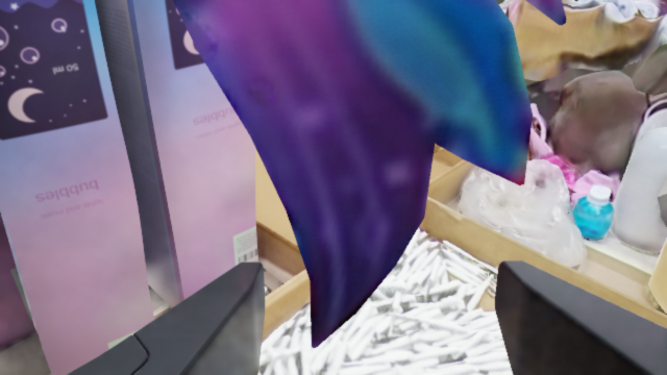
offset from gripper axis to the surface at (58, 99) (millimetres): left: 194, down: 23
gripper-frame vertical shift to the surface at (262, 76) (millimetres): up: 39
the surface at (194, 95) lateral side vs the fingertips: left
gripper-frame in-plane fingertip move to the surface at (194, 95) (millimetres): left: 129, down: 43
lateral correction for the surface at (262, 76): left
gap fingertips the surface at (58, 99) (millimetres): 354
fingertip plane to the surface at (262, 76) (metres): 0.007
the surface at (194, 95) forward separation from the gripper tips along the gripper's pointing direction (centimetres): 40.9
